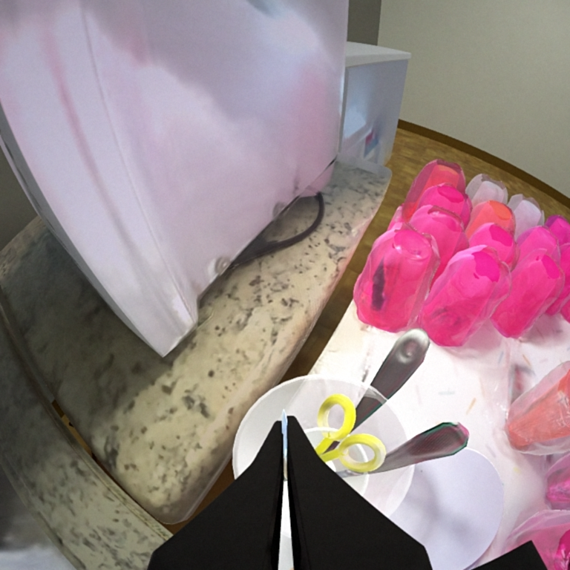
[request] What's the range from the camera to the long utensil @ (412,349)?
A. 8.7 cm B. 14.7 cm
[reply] B. 14.7 cm
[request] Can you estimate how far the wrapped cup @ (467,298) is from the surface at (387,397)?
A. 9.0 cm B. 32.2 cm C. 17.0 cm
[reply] C. 17.0 cm
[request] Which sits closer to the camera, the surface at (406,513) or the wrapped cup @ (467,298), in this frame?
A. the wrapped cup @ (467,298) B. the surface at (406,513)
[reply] B. the surface at (406,513)
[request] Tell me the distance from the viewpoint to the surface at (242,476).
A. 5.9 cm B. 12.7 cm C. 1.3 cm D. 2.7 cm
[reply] A. 5.9 cm
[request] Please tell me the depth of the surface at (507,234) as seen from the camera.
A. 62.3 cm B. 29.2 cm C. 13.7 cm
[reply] B. 29.2 cm
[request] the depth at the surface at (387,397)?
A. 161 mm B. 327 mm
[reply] A. 161 mm
